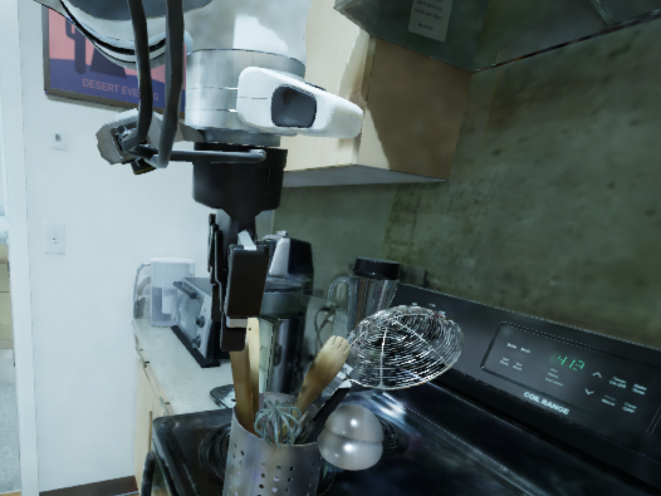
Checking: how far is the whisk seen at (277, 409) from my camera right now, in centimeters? 38.0
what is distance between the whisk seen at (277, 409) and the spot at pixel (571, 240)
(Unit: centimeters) 68.6
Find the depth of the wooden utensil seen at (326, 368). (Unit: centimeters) 49.7
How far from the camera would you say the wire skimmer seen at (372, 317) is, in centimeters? 54.5
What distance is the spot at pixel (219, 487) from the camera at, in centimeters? 52.4
